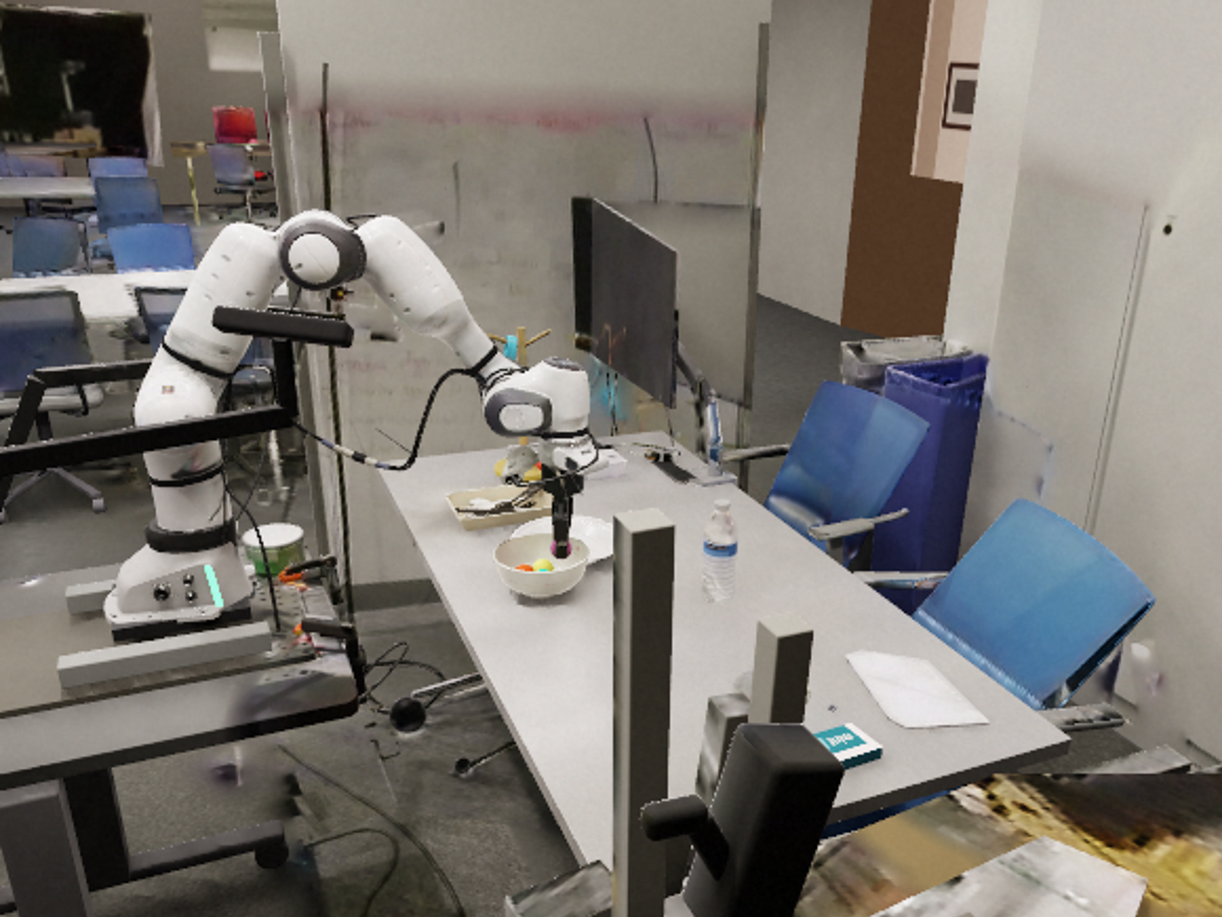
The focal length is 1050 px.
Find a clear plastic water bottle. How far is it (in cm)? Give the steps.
Location: (725, 559)
Edges: (719, 510), (719, 605)
Size in the image = 605 - 510 = 95 px
Physical size ≈ 17.7 cm
Distance from the camera = focal length × physical size / size in the image = 1050 × 17.7 / 95 = 195.6 cm
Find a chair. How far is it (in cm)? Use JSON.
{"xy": [822, 475], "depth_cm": 275.2}
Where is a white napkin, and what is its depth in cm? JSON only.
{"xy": [930, 705], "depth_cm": 162.0}
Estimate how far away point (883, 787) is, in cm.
143.8
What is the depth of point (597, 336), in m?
3.28
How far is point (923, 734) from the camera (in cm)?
155.7
